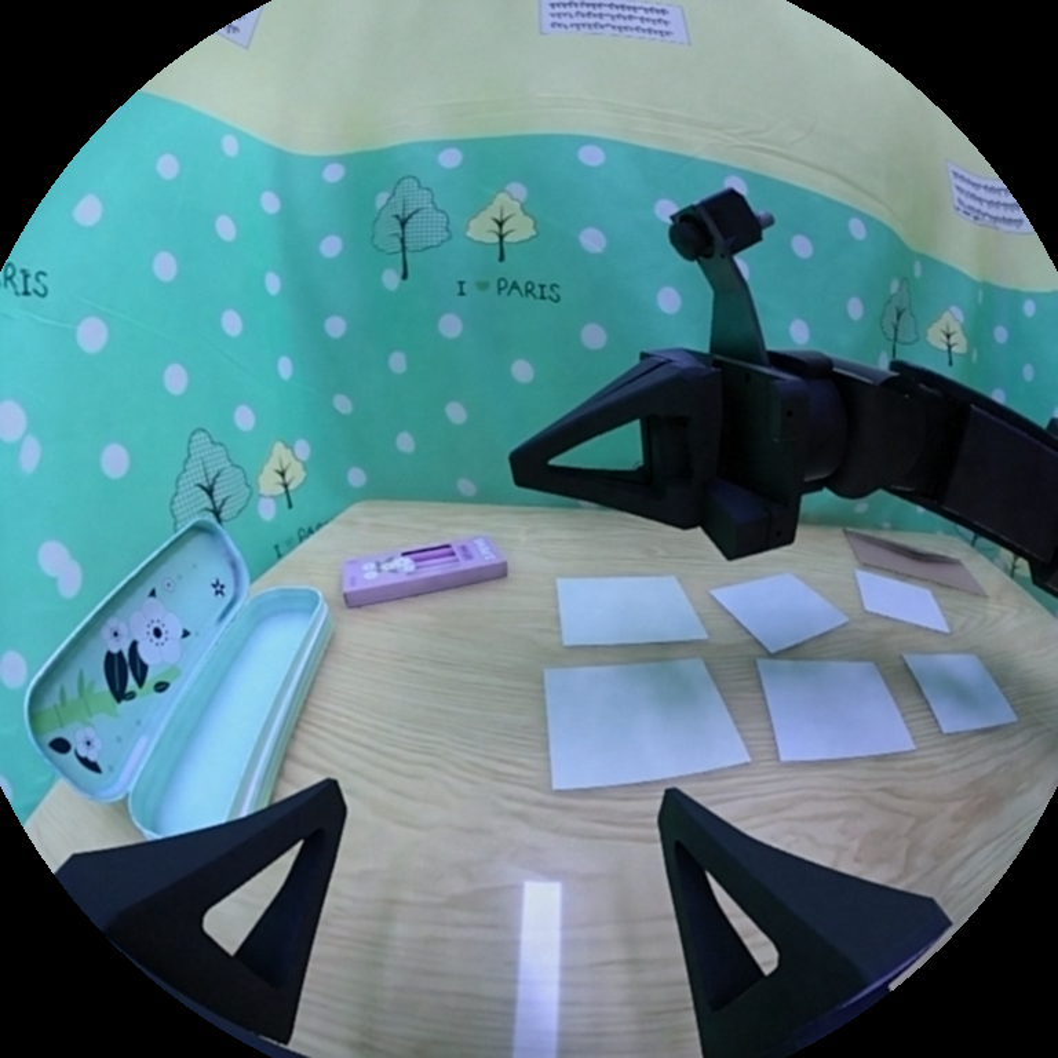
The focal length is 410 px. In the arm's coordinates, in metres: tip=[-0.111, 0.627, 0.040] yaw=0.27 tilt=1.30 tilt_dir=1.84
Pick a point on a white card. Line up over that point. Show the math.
White card: at (776, 626)
Where the gripper would land: (509, 887)
Offset right in the image ≈ 0.206 m
Offset up in the image ≈ 0.170 m
Image right, in the arm's axes = (cos(yaw), sin(yaw)) = (cos(0.27), sin(0.27)) = (0.964, 0.267)
Image up, in the arm's axes = (-sin(yaw), cos(yaw)) = (-0.267, 0.964)
Move = offset right × image right + offset up × image up = 0.206 × (0.964, 0.267) + 0.170 × (-0.267, 0.964) = (0.153, 0.219) m
Goal = tip + move = (-0.111, 0.627) + (0.153, 0.219) = (0.042, 0.846) m
Length of the move = √(0.153² + 0.219²) = 0.267 m
Already lined up (within 0.02 m)? 0.267 ≥ 0.02, so no
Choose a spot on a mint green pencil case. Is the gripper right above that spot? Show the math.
Mint green pencil case: at (196, 700)
Where the gripper would land: (509, 887)
Offset right in the image ≈ -0.202 m
Offset up in the image ≈ 0.067 m
Image right, in the arm's axes = (cos(yaw), sin(yaw)) = (cos(0.27), sin(0.27)) = (0.964, 0.267)
Image up, in the arm's axes = (-sin(yaw), cos(yaw)) = (-0.267, 0.964)
Move = offset right × image right + offset up × image up = -0.202 × (0.964, 0.267) + 0.067 × (-0.267, 0.964) = (-0.213, 0.011) m
Goal = tip + move = (-0.111, 0.627) + (-0.213, 0.011) = (-0.324, 0.638) m
Length of the move = √((-0.213)² + 0.011²) = 0.213 m
Lined up (within 0.02 m)? 0.213 ≥ 0.02, so no
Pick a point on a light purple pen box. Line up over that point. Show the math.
Light purple pen box: at (482, 561)
Where the gripper would land: (509, 887)
Offset right in the image ≈ -0.032 m
Offset up in the image ≈ 0.256 m
Image right, in the arm's axes = (cos(yaw), sin(yaw)) = (cos(0.27), sin(0.27)) = (0.964, 0.267)
Image up, in the arm's axes = (-sin(yaw), cos(yaw)) = (-0.267, 0.964)
Move = offset right × image right + offset up × image up = -0.032 × (0.964, 0.267) + 0.256 × (-0.267, 0.964) = (-0.099, 0.238) m
Goal = tip + move = (-0.111, 0.627) + (-0.099, 0.238) = (-0.210, 0.865) m
Length of the move = √((-0.099)² + 0.238²) = 0.258 m
Already lined up (within 0.02 m)? 0.258 ≥ 0.02, so no
